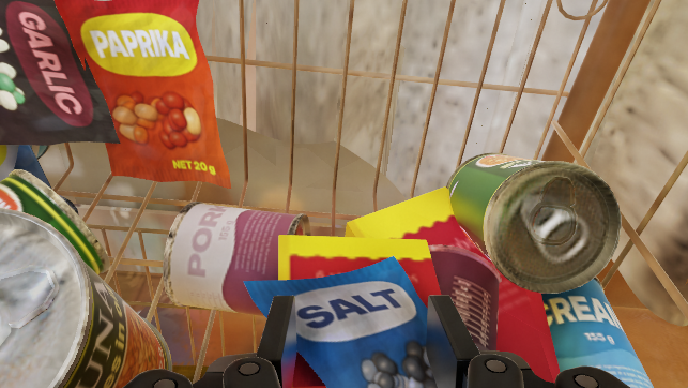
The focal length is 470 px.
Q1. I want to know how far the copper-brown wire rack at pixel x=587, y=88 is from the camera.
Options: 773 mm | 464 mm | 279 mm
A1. 279 mm

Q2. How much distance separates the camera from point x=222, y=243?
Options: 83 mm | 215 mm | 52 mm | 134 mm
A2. 215 mm

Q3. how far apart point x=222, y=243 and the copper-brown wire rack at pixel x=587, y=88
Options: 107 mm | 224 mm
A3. 224 mm

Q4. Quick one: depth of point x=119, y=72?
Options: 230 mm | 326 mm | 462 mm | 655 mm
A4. 230 mm

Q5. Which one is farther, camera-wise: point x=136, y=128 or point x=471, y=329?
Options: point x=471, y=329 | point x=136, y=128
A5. point x=136, y=128

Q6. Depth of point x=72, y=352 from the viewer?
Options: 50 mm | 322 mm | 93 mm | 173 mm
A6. 93 mm

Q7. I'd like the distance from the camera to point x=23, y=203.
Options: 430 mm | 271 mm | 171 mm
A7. 171 mm

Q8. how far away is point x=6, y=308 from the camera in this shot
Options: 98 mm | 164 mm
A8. 98 mm

